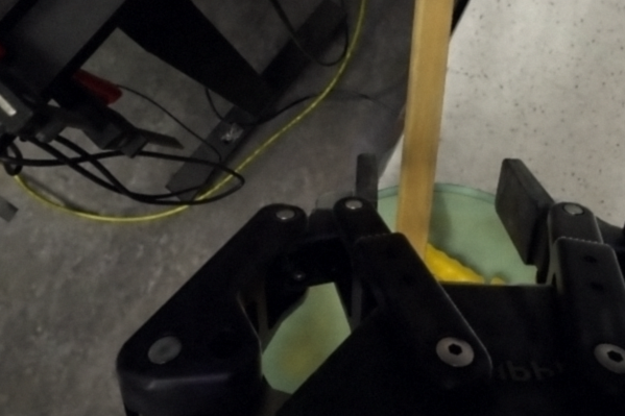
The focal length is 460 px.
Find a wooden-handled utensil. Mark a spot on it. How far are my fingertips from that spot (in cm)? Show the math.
Where the fingertips would meet: at (435, 175), depth ≈ 17.3 cm
Wooden-handled utensil: at (418, 201), depth ≈ 20.6 cm
Forward = object depth - fingertip depth = 20.6 - 17.3 = 3.3 cm
Right of the fingertips ≈ -0.2 cm
Down from the fingertips ≈ 1.4 cm
Distance = √(forward² + right² + down²) = √(3.3² + (-0.2)² + 1.4²) = 3.6 cm
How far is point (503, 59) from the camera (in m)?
0.309
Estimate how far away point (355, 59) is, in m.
1.189
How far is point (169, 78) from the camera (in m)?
1.183
